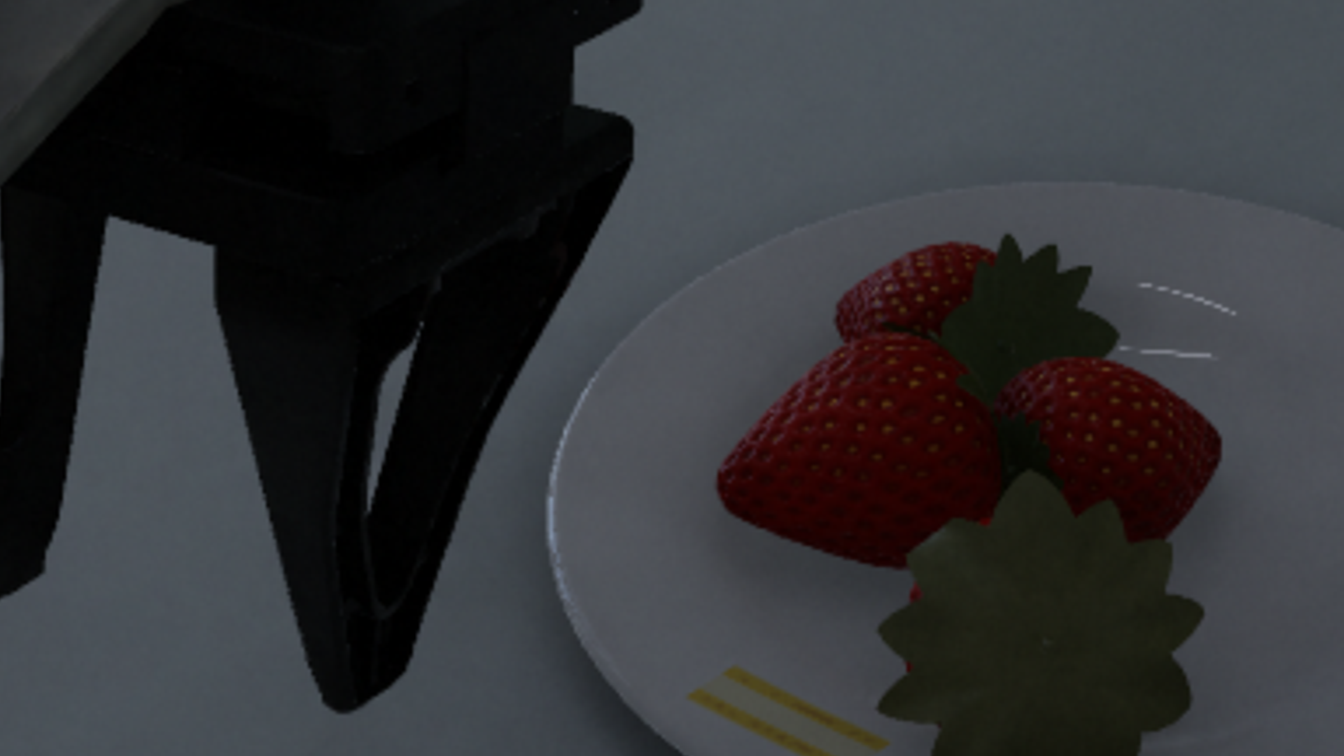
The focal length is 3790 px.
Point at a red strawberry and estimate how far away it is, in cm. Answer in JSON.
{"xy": [985, 642], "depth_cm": 52.4}
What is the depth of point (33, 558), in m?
0.51
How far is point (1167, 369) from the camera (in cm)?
60.6
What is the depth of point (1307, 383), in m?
0.59
